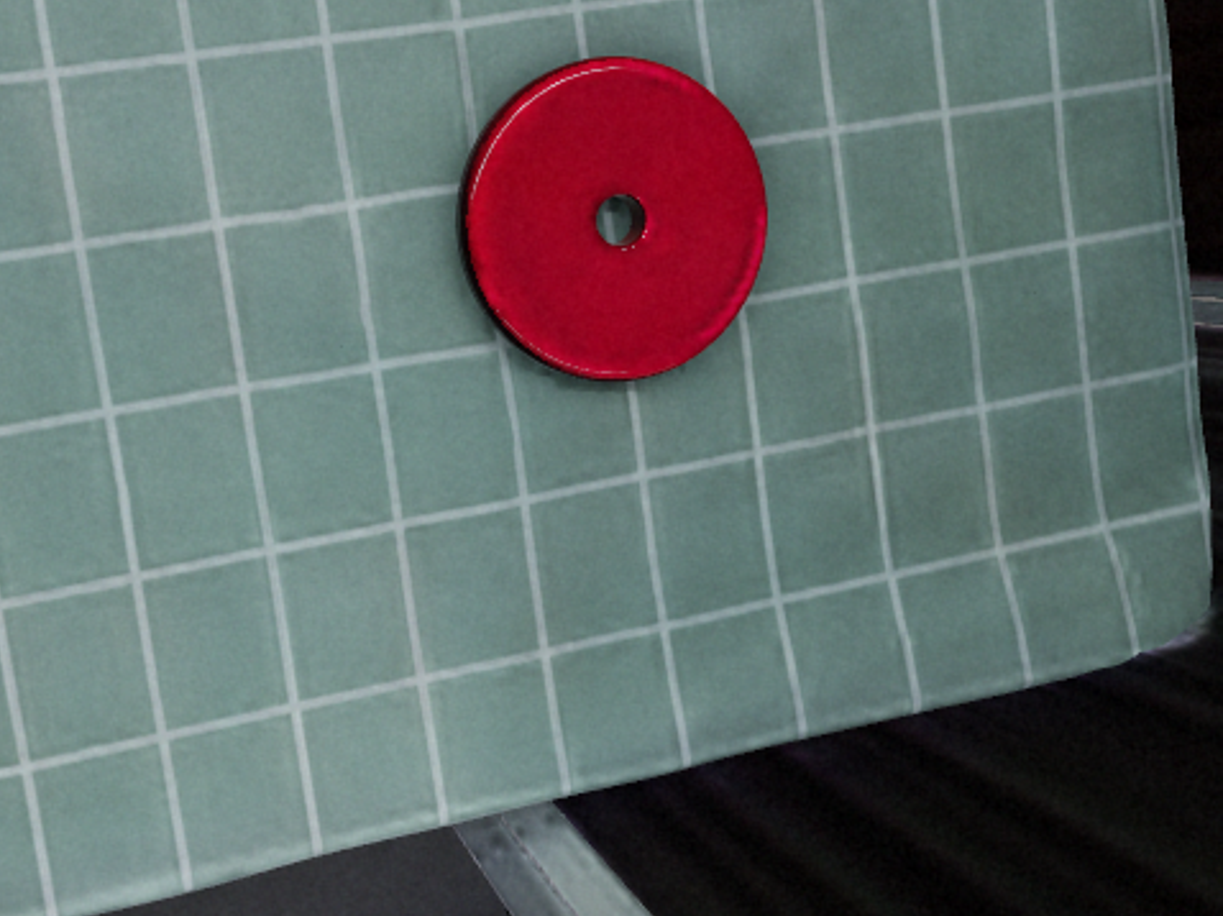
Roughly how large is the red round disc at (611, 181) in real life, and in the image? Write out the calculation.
Real size: about 9.5 cm
Opposite edges: (611, 56), (611, 380)
Size in pixels = 380 - 56 = 324 px
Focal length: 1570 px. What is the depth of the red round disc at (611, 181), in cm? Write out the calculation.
Distance = focal length * real size / size in pixels = 1570 * 9.5 / 324 = 46.0 cm
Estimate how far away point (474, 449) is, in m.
0.468
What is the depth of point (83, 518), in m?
0.443
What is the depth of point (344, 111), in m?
0.453
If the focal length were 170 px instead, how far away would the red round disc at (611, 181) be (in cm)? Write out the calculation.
Distance = focal length * real size / size in pixels = 170 * 9.5 / 324 = 5.0 cm
